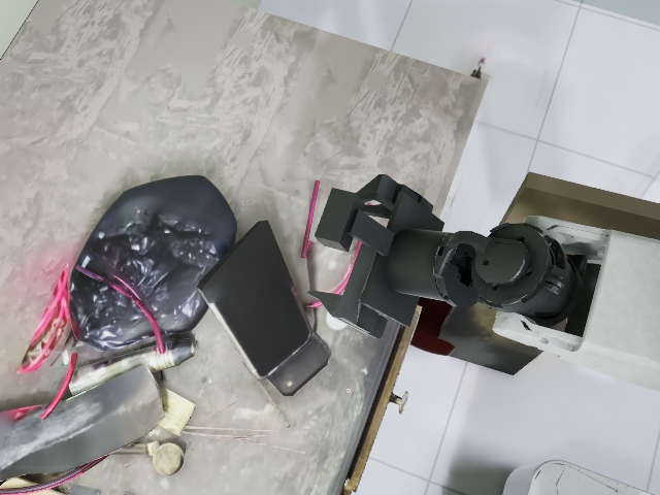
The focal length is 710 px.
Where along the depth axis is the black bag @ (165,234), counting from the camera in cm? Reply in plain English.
79.7 centimetres, roughly.
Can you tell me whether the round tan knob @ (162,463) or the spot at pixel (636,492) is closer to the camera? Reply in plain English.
Looks like the round tan knob @ (162,463).
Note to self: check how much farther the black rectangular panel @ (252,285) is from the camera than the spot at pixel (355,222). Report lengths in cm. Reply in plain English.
I'd say 17.5 centimetres.
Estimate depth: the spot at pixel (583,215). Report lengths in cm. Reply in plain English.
It's about 74.9 centimetres away.
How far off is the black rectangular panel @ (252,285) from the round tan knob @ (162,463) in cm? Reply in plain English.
Somewhere around 20.7 centimetres.
